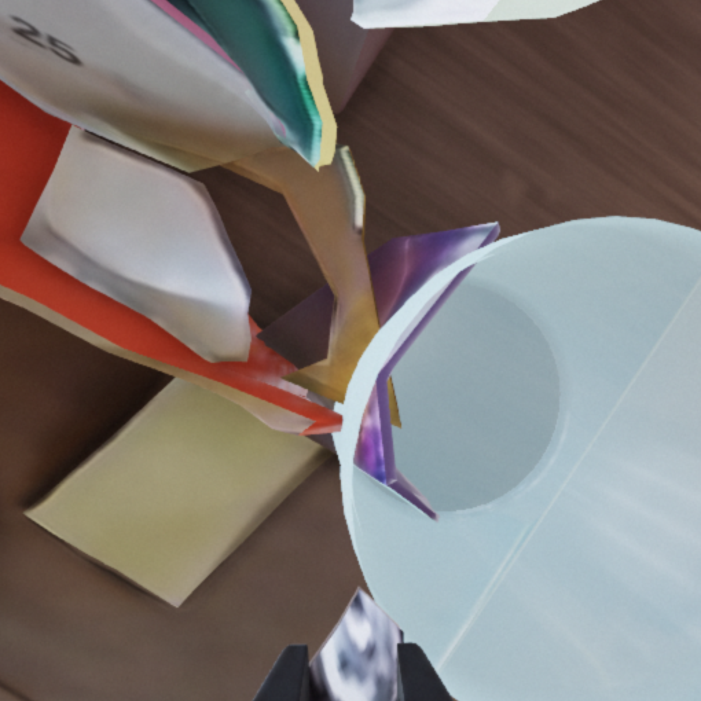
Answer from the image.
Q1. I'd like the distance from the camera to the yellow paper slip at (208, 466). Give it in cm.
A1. Somewhere near 28.9 centimetres.

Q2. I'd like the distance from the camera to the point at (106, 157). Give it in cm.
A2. Somewhere near 21.3 centimetres.

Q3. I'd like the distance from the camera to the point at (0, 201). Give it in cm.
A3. Somewhere near 22.0 centimetres.

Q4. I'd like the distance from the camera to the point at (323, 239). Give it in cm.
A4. Somewhere near 20.7 centimetres.

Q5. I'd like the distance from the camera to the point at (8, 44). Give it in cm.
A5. Somewhere near 19.6 centimetres.

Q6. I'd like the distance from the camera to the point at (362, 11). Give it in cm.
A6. Somewhere near 13.4 centimetres.

